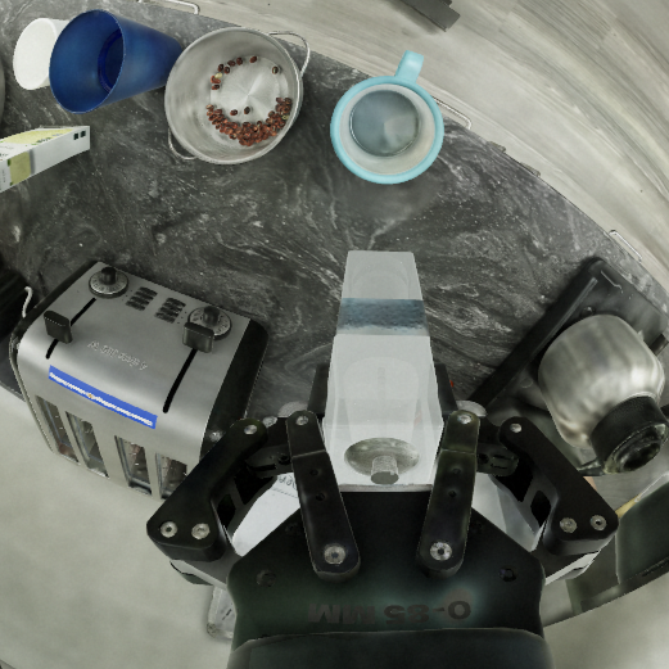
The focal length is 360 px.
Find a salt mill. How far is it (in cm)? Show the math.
Pixel: (373, 344)
Endpoints: (330, 367), (433, 367)
Size in pixels = 433 - 330 = 103 px
Actual size ~ 4.5 cm
Depth = focal length * actual size / size in pixels = 360 * 4.5 / 103 = 15.7 cm
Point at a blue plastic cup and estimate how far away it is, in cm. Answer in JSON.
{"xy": [85, 50], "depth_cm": 17.7}
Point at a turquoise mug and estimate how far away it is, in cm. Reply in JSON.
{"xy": [371, 143], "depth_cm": 31.1}
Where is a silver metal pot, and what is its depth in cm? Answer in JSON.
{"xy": [195, 95], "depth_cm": 27.5}
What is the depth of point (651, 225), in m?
1.21
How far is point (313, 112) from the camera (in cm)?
30.1
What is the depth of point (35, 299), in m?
0.41
